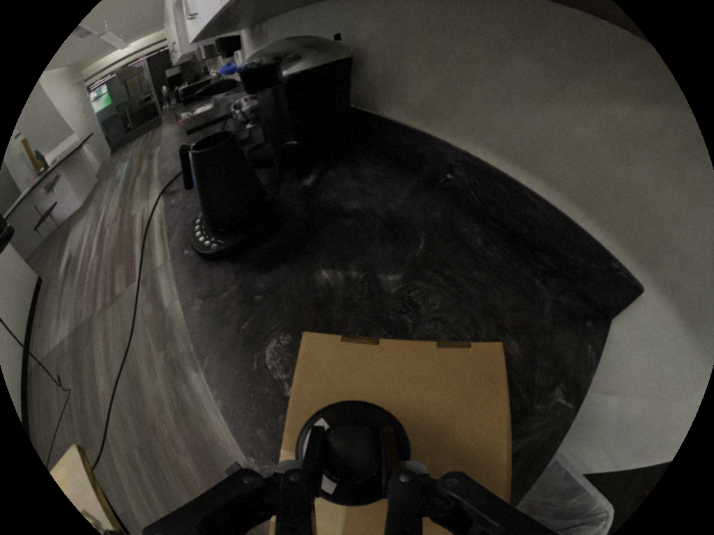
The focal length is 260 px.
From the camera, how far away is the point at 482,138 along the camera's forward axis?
42.7 centimetres

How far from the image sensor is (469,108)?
0.407m

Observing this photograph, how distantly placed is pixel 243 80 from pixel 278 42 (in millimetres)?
122

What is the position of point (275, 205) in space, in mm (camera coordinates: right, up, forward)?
(-157, 118, 463)

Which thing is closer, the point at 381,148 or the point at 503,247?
the point at 503,247

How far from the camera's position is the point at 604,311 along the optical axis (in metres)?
0.331

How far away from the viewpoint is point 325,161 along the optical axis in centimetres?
62.1

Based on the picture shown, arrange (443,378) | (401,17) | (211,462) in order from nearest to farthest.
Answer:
(443,378) → (401,17) → (211,462)

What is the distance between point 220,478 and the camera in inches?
29.74

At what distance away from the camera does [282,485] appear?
0.231 ft

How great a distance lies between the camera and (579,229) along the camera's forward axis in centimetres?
33.0

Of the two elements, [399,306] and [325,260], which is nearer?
[399,306]

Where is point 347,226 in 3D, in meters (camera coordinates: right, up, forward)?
(-0.017, 0.075, 0.463)

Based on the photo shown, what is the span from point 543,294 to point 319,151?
0.587m

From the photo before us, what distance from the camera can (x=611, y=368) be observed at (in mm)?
349

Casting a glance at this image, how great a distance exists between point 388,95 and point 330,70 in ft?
0.569

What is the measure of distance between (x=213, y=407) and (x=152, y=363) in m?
0.517
